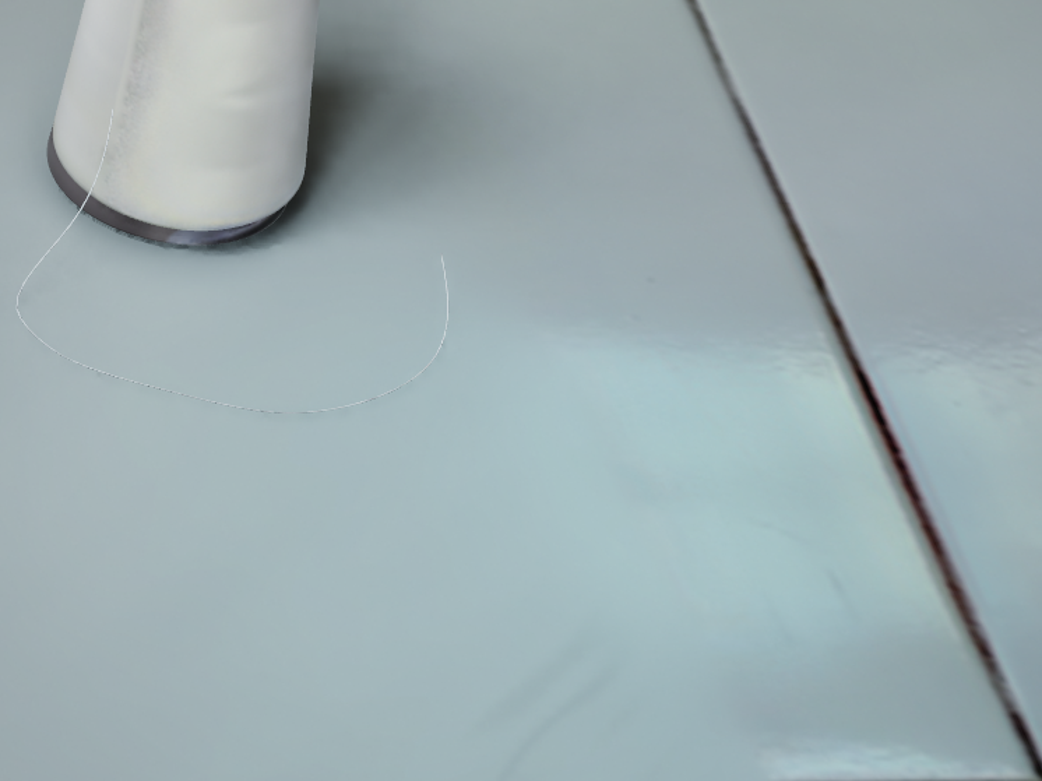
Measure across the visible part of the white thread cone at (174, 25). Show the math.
Actual span ≈ 4.6 cm
Endpoints: (85, 2), (314, 62)
Span in the image = √((314 - 85)² + (62 - 2)²) = 237 px
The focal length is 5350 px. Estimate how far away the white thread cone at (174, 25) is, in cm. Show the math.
Depth = focal length · actual span / span in the image = 5350 · 4.6 / 237 = 103.8 cm
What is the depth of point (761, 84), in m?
1.14
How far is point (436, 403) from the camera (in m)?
1.03
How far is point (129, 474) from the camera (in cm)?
99.2
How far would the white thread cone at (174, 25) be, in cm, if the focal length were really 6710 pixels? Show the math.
Depth = focal length · actual span / span in the image = 6710 · 4.6 / 237 = 130.2 cm
